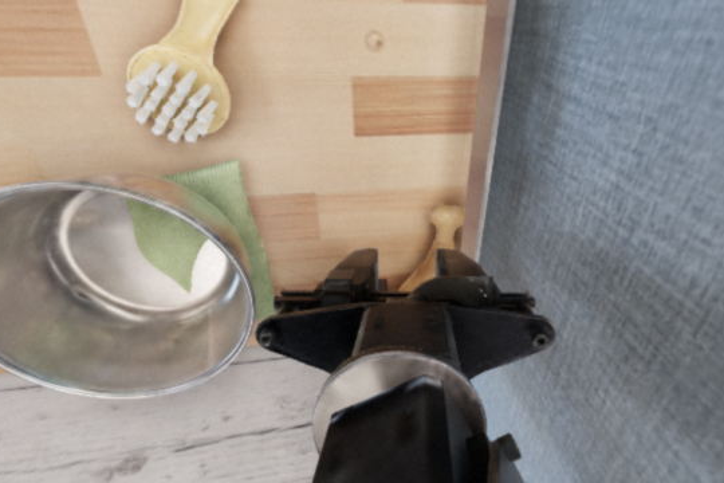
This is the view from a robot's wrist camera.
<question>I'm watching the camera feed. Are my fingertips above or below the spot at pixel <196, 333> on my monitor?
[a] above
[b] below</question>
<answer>[a]</answer>
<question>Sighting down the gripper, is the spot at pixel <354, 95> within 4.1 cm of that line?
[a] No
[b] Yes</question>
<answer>[a]</answer>
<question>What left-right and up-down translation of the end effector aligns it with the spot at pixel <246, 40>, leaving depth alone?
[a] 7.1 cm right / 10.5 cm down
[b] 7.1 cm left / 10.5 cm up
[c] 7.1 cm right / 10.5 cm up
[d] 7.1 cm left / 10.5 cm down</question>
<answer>[b]</answer>
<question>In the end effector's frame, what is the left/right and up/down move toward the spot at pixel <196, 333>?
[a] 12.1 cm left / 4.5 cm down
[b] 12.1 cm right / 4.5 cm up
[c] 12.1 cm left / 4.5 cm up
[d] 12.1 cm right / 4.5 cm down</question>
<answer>[a]</answer>
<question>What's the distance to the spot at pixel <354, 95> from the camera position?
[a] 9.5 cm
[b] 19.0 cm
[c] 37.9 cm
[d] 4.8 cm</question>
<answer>[b]</answer>
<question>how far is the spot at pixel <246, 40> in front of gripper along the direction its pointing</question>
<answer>0.6 cm</answer>
